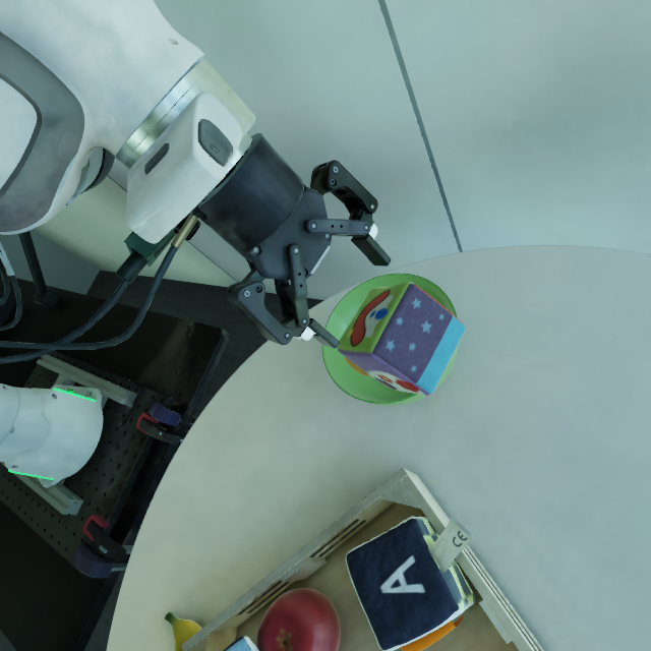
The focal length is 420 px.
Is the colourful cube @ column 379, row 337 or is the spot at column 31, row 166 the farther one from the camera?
The colourful cube @ column 379, row 337 is farther.
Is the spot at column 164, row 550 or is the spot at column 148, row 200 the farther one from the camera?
The spot at column 164, row 550 is farther.
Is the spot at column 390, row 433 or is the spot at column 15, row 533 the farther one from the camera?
The spot at column 15, row 533 is farther.
